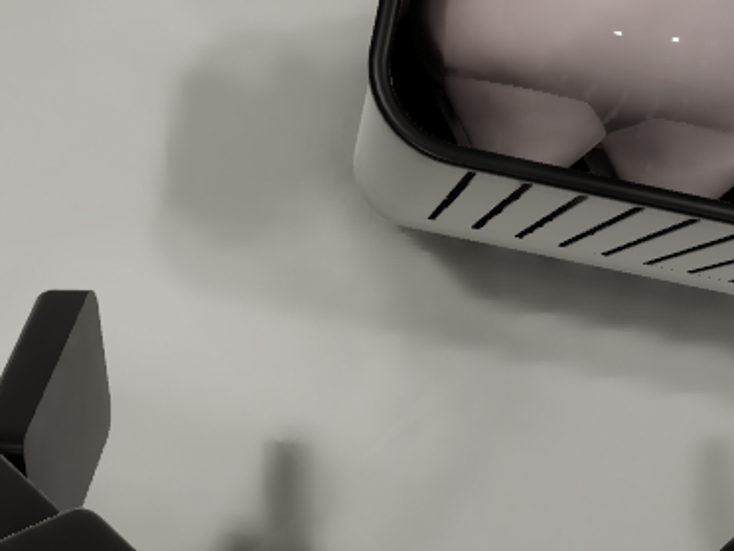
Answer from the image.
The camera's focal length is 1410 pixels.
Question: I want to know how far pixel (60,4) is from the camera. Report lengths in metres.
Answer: 0.338 metres

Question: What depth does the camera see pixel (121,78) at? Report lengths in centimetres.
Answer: 33.7 centimetres

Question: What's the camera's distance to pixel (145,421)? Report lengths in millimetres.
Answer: 328 millimetres

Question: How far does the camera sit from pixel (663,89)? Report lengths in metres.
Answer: 0.256 metres

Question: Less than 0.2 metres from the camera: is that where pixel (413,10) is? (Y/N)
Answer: N

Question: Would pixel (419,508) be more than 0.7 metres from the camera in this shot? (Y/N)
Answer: N

